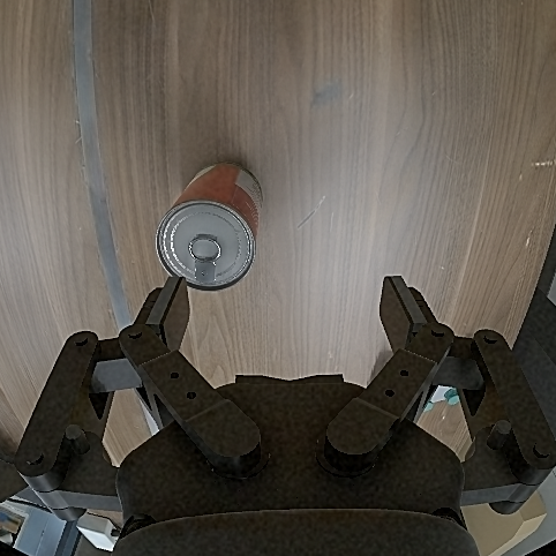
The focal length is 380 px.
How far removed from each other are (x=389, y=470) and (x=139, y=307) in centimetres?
35.6

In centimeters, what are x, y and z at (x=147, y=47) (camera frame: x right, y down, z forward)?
(-10.9, -18.5, 26.0)

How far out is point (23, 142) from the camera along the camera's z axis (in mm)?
297

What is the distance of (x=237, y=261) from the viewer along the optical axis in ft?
0.82

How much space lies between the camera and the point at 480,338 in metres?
0.12

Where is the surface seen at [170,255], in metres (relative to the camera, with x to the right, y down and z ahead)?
(-0.072, -0.014, 0.247)

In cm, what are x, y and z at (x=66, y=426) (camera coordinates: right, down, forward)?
(-5.4, 4.0, 8.5)

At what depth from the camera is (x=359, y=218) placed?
337 millimetres

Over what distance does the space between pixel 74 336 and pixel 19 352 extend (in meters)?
0.44

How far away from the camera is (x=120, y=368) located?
119 millimetres

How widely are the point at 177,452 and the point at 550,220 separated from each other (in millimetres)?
417

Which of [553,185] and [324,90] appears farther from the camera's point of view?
[553,185]

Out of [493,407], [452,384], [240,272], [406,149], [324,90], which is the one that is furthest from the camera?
[406,149]

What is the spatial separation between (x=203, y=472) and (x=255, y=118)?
27.6cm

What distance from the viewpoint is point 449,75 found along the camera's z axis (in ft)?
0.88

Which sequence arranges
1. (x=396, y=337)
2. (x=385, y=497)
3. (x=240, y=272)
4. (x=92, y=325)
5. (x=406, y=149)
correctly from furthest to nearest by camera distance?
(x=92, y=325)
(x=406, y=149)
(x=240, y=272)
(x=396, y=337)
(x=385, y=497)

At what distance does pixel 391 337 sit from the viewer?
0.492ft

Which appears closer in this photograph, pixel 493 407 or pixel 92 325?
pixel 493 407

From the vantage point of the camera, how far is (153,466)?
0.260 ft

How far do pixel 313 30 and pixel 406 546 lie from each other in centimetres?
31.4

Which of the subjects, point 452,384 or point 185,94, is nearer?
point 452,384

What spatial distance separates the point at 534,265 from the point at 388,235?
189 mm

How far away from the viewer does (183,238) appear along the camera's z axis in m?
0.24
